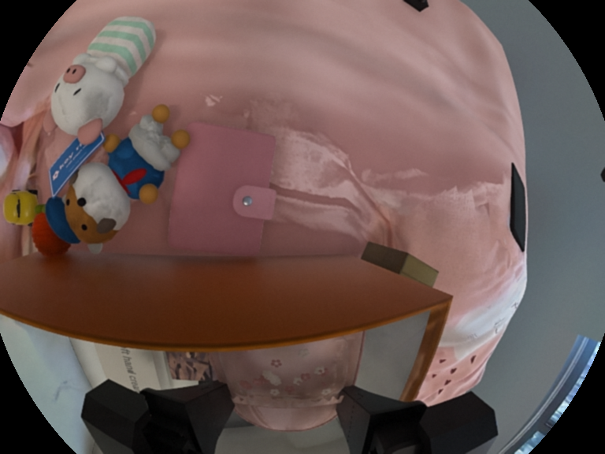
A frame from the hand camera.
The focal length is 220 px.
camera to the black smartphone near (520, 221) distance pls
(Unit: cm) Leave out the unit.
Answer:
22.5
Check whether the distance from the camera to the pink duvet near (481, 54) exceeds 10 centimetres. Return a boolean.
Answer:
true
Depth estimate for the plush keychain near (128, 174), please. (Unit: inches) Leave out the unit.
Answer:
4.3
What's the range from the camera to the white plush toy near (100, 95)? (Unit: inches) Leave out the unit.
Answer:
3.1
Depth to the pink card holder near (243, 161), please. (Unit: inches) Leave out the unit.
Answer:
5.7
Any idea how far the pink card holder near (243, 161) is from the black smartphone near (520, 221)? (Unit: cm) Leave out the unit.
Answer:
39.1
